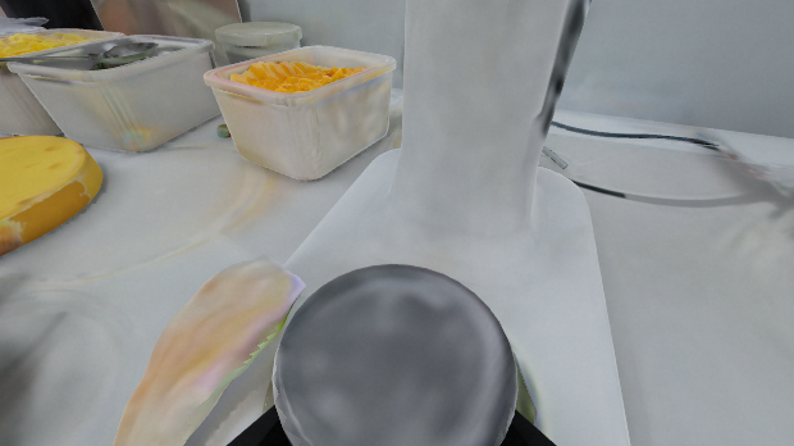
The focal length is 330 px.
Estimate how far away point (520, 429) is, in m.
0.08
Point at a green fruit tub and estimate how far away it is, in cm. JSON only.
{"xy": [141, 113], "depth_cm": 42.3}
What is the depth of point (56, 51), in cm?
44.1
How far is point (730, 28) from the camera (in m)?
0.47
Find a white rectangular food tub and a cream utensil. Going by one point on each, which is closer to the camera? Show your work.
White rectangular food tub: at (332, 112), depth ≈ 36.9 cm
Cream utensil: at (260, 283), depth ≈ 16.7 cm
Compare the depths: 16.7 < 36.9
Closer: cream utensil
